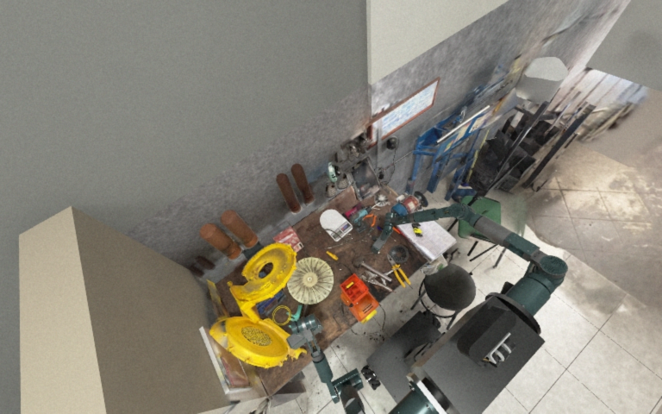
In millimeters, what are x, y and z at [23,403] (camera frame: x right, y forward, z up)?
(-639, 540, -408)

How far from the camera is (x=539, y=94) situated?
2.047 metres

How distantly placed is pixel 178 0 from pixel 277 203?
94.6cm

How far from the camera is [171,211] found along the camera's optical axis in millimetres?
1070

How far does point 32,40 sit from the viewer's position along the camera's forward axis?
573 mm

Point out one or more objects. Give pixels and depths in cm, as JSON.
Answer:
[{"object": "orange plastic housing", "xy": [363, 307], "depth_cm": 125.4}, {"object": "beige fan impeller", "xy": [304, 290], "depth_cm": 144.8}, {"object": "round stool", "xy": [447, 288], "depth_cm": 167.8}, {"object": "white kitchen scale", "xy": [340, 228], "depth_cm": 164.7}, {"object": "yellow blower housing cover", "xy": [287, 258], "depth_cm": 141.3}]

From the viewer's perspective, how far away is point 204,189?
1.098 metres

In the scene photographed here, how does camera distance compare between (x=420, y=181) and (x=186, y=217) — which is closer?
(x=186, y=217)

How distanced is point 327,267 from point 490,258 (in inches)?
67.54

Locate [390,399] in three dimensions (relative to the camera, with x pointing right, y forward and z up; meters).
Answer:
(0.449, 1.946, -1.444)

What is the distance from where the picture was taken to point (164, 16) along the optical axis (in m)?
0.678

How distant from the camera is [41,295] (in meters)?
0.670

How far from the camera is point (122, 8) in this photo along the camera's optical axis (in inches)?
24.56

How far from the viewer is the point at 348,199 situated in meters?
1.774

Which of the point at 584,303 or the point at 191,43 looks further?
the point at 584,303

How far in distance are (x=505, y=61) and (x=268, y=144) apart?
79.22 inches

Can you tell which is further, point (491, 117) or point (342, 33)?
point (491, 117)

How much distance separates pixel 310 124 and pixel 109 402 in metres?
1.111
